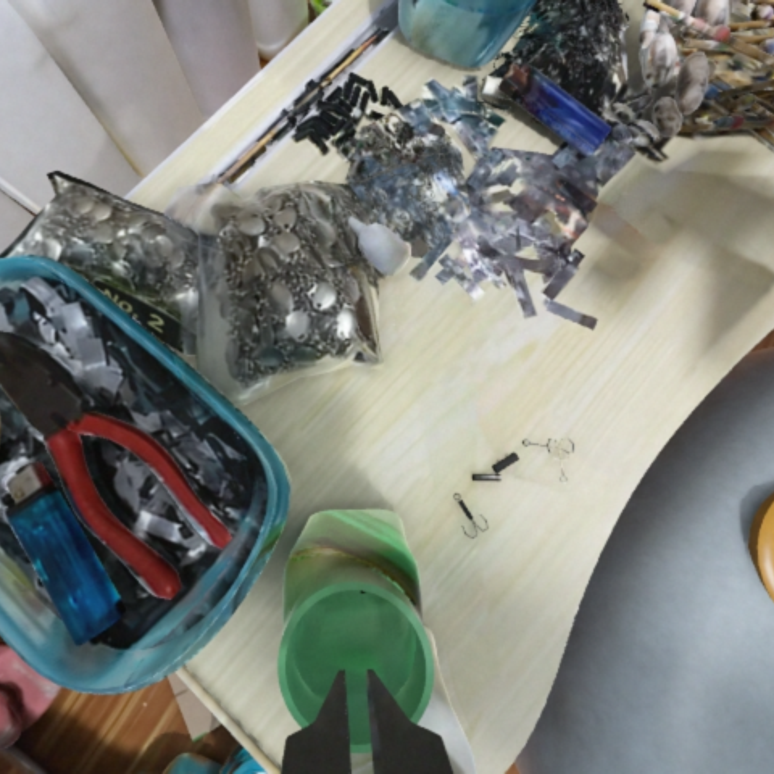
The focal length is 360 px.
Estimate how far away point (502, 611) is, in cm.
21.3
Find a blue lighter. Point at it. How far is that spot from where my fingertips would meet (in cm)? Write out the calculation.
Where the fingertips would meet: at (355, 673), depth ≈ 10.6 cm
Blue lighter: at (31, 515), depth ≈ 16.7 cm
Forward = object depth − fingertip depth = 16.7 − 10.6 = 6.1 cm
Right of the fingertips ≈ -14.7 cm
Down from the fingertips ≈ -2.5 cm
Straight-line distance = √(forward² + right² + down²) = √(6.1² + (-14.7)² + (-2.5)²) = 16.1 cm
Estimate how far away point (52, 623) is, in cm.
17.0
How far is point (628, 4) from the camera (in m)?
0.274
